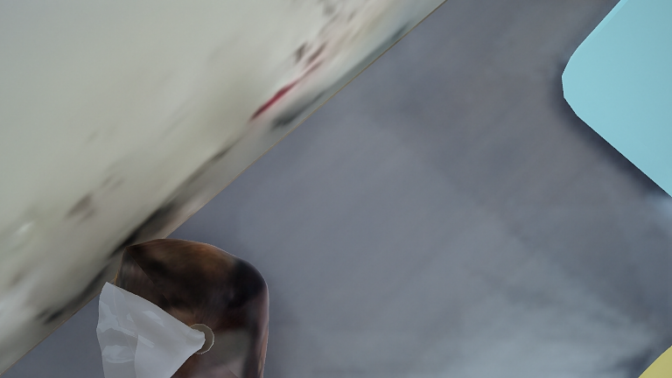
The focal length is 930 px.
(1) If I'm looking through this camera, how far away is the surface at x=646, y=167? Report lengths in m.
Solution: 0.458
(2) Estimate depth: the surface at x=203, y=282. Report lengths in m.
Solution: 0.375
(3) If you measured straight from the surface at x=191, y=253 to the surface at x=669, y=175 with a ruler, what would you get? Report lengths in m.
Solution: 0.233
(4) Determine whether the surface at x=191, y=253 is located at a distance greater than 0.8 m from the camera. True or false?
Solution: False
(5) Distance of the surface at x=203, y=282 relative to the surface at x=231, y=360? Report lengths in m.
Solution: 0.034
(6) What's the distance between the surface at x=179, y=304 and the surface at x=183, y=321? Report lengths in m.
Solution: 0.008
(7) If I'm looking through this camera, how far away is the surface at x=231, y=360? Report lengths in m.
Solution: 0.368
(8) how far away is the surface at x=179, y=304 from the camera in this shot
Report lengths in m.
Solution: 0.369
